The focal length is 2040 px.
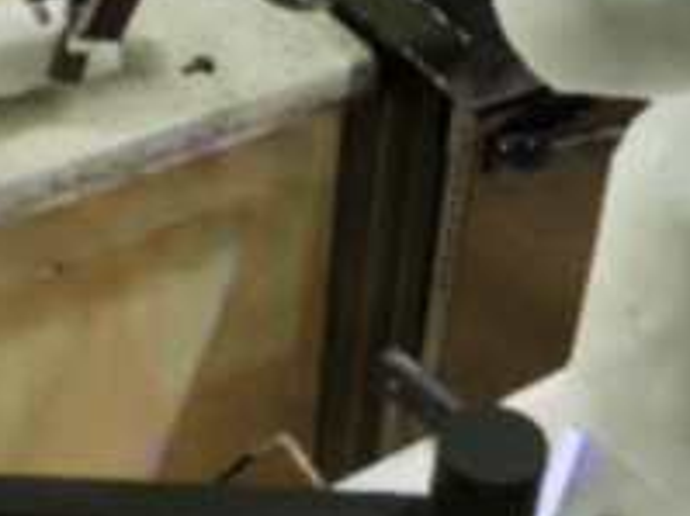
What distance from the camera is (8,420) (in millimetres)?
1394

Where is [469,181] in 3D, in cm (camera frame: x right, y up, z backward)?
(8.0, 4.9, -132.1)

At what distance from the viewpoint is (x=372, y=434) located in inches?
60.44

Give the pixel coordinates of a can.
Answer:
(8, 50)

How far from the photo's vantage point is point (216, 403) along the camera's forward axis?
1519mm

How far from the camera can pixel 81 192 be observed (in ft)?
4.120

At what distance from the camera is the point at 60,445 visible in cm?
144.1

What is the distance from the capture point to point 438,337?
4.629 ft

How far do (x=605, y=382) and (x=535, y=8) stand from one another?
0.239 meters

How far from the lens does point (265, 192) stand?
1.419 metres

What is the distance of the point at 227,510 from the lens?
64.9cm

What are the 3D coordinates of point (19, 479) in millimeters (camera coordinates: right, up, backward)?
(-105, -72, -652)
